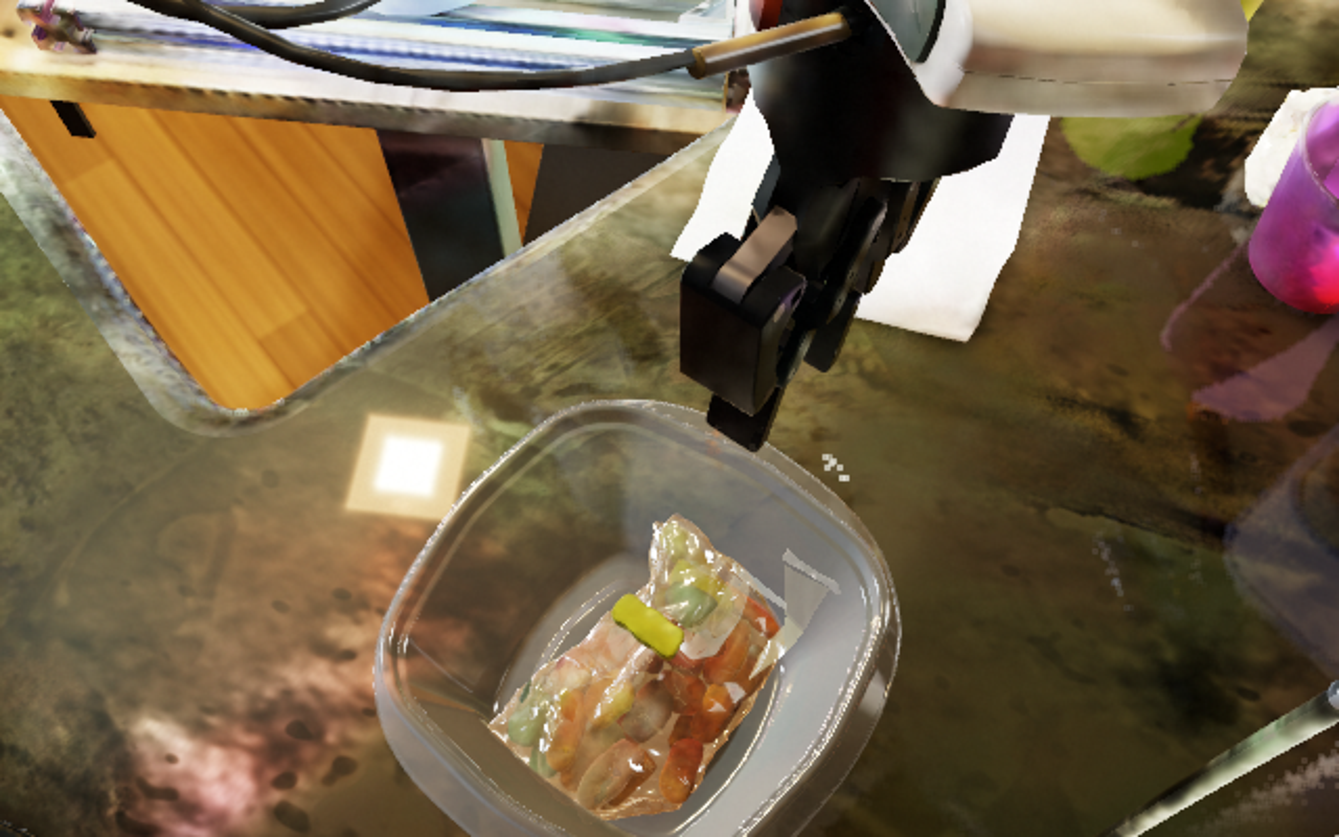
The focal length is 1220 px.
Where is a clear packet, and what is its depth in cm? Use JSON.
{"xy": [637, 745], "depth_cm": 46.6}
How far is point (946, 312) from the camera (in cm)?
58.5
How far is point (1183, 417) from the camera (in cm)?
56.8
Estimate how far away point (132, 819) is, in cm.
47.9
